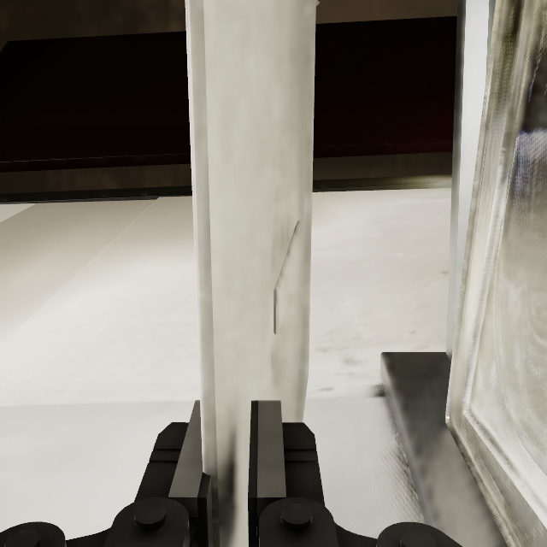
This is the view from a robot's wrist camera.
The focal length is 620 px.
1. How far away from the viewer does the spot at pixel (482, 203) sit in cm?
38.7cm.
2. Compute the depth difference, the spot at pixel (522, 541) minus the spot at pixel (214, 409). (Unit: cm)
By about 20.1cm.
3. Tell me: the spot at pixel (461, 26) or the spot at pixel (220, 385), which is nearer the camera?
The spot at pixel (220, 385), it seems.
4. I'd like to know how much farther the spot at pixel (411, 383) is than the spot at pixel (239, 147) from where the camera is. (Unit: cm)
Roughly 37.7cm farther from the camera.
5. How much distance lies between the spot at pixel (482, 203) and the spot at pixel (220, 385), point to point in cm?
About 31.7cm apart.
6. Using depth, how far is the spot at pixel (461, 26) from the spot at pixel (411, 383) in cm?
Roughly 28.7cm in a straight line.
7. How far do you reckon the spot at pixel (522, 541) is from the spot at pixel (239, 147) in cm?
Around 26.8cm.
